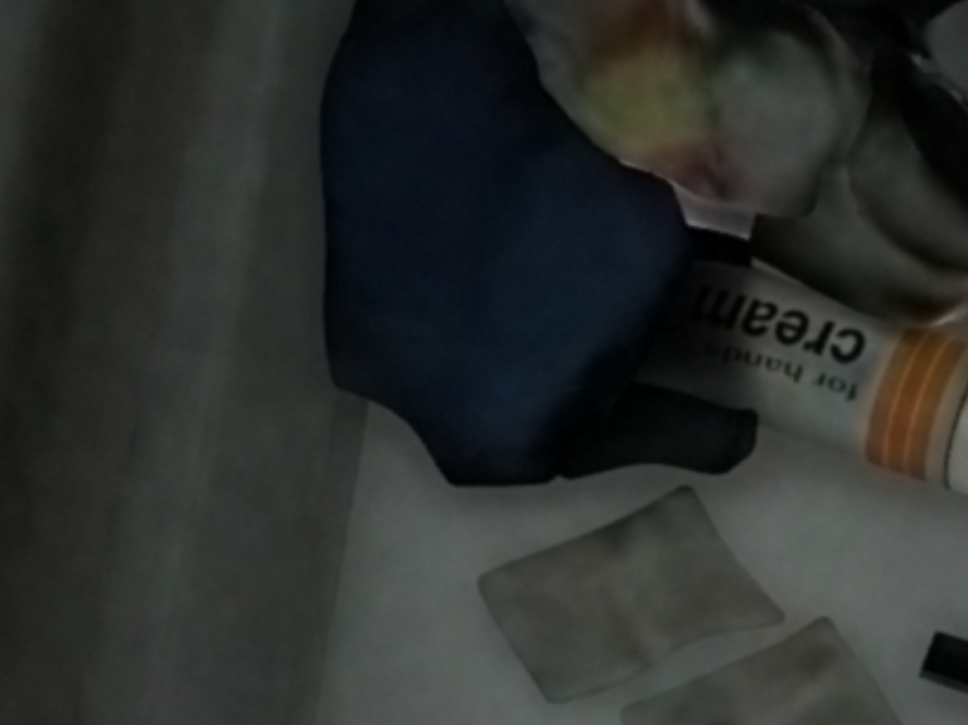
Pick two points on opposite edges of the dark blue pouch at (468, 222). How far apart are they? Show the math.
Physical size ≈ 7.4 cm
Edges: (325, 225), (684, 219)
Size in pixels = √((684 − 325)² + (225 − 219)²) = 359 px
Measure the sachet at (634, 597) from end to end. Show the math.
Physical size ≈ 4.8 cm
Edges: (513, 651), (732, 554)
Size in pixels = √((732 − 513)² + (651 − 554)²) = 240 px
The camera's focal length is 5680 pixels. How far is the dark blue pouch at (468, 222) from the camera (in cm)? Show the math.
Depth = focal length × physical size ÷ size in pixels = 5680 × 7.4 ÷ 359 = 117.1 cm
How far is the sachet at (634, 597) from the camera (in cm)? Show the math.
Depth = focal length × physical size ÷ size in pixels = 5680 × 4.8 ÷ 240 = 113.6 cm
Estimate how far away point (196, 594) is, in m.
1.09
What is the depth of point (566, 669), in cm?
113.6
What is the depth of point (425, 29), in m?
1.16
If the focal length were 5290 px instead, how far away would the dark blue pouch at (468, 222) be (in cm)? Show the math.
Depth = focal length × physical size ÷ size in pixels = 5290 × 7.4 ÷ 359 = 109.0 cm
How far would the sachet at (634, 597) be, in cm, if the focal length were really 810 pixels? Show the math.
Depth = focal length × physical size ÷ size in pixels = 810 × 4.8 ÷ 240 = 16.2 cm
